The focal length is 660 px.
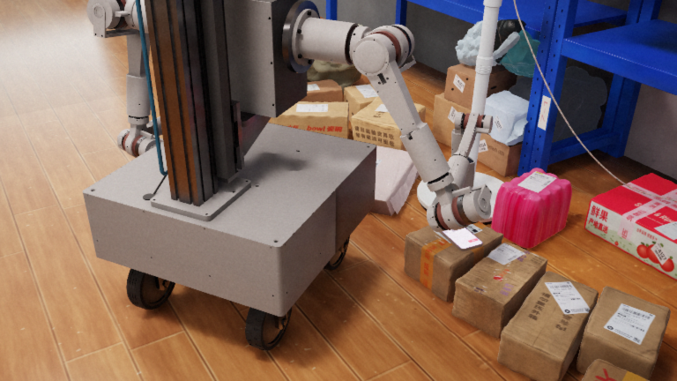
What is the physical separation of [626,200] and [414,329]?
0.875 meters

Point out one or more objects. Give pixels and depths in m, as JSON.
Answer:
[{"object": "pink wrapped pack", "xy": [526, 213], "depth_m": 2.027}, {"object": "brown cardboard box", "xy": [543, 332], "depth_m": 1.594}]

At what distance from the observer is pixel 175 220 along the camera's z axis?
1.502 meters

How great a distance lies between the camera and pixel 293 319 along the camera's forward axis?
1785mm

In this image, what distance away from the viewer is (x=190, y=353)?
167.1 cm

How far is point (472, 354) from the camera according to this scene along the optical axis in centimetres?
167.6

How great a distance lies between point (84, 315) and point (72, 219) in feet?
1.745

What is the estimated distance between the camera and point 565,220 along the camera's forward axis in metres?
2.169

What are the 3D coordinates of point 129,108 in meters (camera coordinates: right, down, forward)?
(-0.594, -0.231, 1.860)

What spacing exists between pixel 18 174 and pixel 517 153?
189.8 cm

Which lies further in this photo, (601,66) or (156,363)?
(601,66)

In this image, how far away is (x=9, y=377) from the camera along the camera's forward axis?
1.595 m

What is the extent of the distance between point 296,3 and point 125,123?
167.6 cm

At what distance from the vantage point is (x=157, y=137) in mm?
1524

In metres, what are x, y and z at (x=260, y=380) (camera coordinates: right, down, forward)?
(-0.189, 0.461, 1.592)

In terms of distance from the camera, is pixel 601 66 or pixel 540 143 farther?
pixel 540 143

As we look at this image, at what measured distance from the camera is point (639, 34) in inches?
86.96

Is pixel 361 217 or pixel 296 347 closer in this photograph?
pixel 296 347
